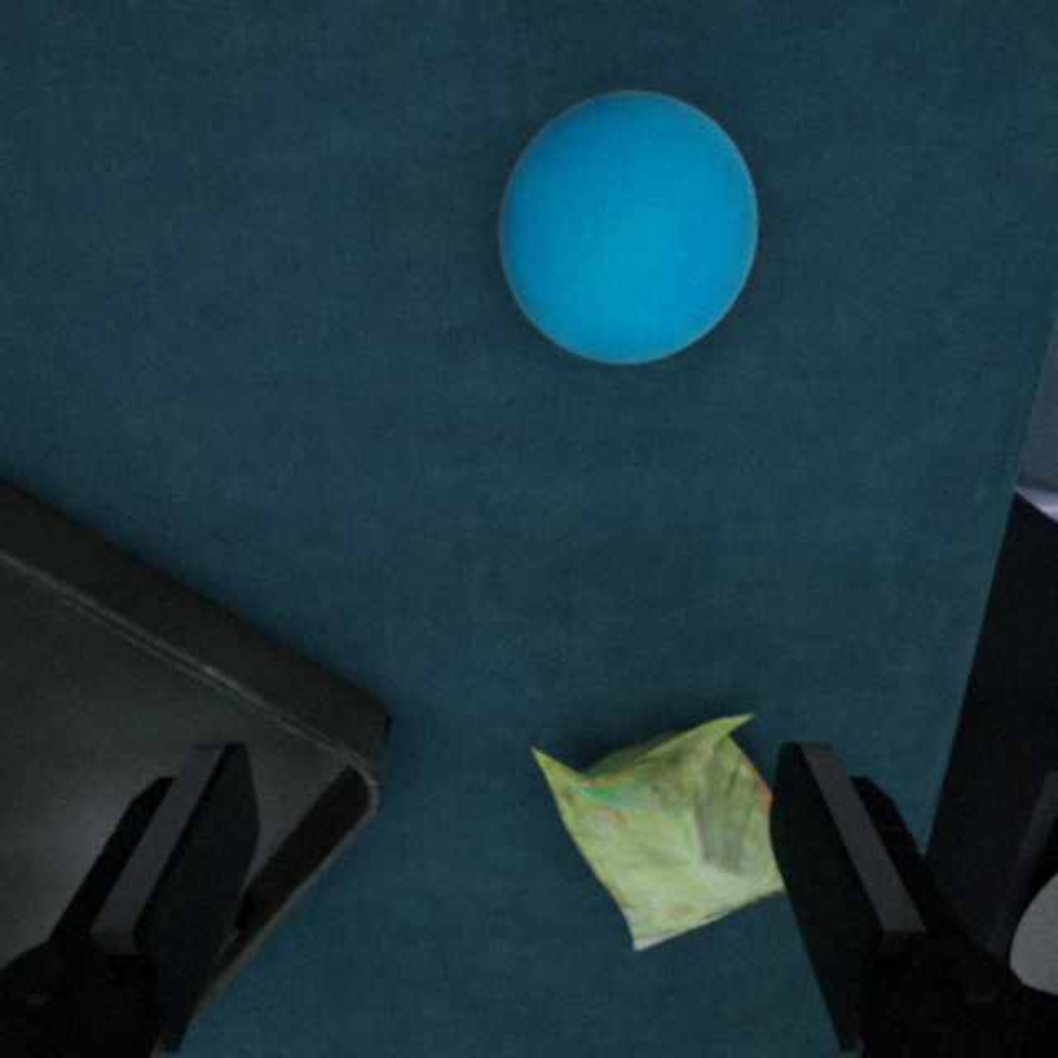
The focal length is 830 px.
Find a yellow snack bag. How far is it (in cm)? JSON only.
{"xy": [657, 799], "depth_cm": 28.8}
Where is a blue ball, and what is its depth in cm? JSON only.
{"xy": [662, 223], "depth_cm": 18.3}
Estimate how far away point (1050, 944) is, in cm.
32.7
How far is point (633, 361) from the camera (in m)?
0.215
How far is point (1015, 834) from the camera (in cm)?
34.8
